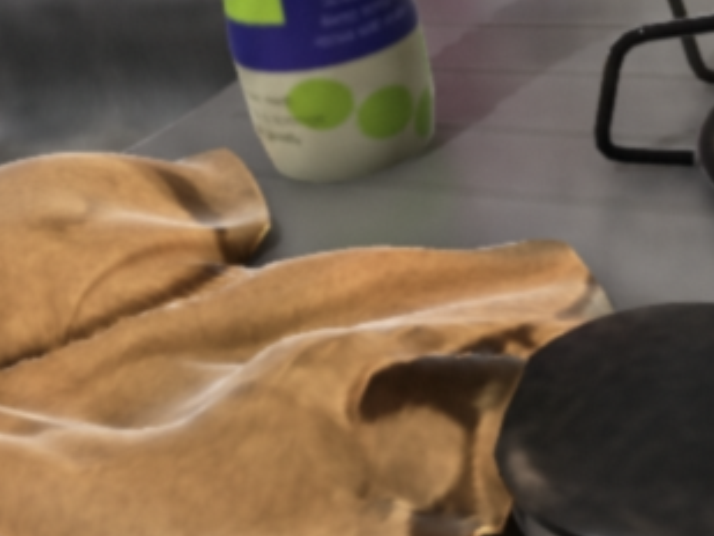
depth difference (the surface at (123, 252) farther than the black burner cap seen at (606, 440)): 11.1 centimeters
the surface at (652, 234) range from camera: 30.5 centimeters
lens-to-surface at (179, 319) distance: 30.1 centimeters
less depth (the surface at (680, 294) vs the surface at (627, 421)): The surface at (627, 421)
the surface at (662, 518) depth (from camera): 18.3 centimeters
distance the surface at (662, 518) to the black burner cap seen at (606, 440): 2.2 centimeters
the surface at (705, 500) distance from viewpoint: 18.4 centimeters
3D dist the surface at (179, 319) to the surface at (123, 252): 2.8 centimeters
